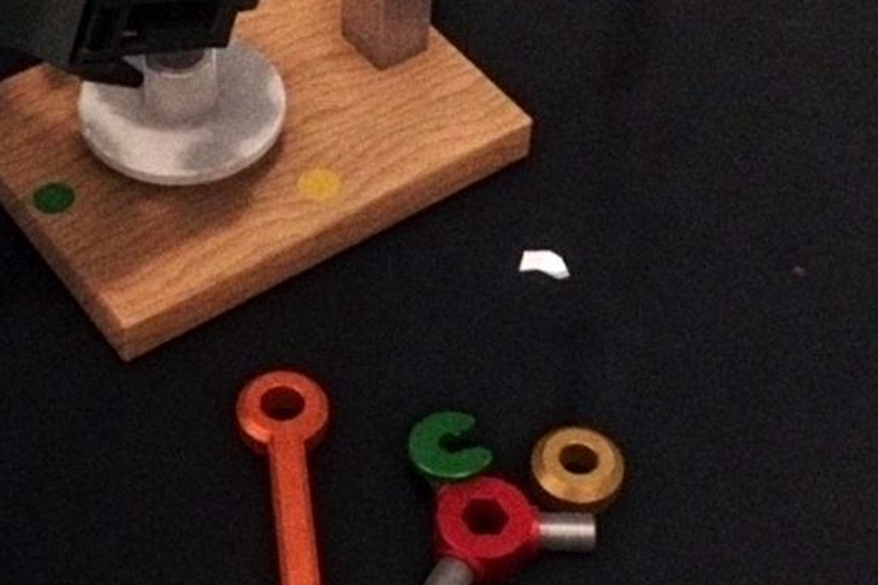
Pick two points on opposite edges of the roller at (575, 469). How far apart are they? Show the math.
Actual span: about 2.5 cm
Edge pixels: (530, 468), (623, 472)
Span in pixels = sqrt((623 - 530)^2 + (472 - 468)^2) = 93 px
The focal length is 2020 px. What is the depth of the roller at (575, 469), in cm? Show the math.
Depth = focal length * actual span / span in pixels = 2020 * 2.5 / 93 = 54.3 cm
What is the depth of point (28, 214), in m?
0.617
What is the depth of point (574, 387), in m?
0.586
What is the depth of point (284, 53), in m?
0.661
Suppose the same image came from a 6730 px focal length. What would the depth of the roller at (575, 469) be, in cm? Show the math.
Depth = focal length * actual span / span in pixels = 6730 * 2.5 / 93 = 180.9 cm
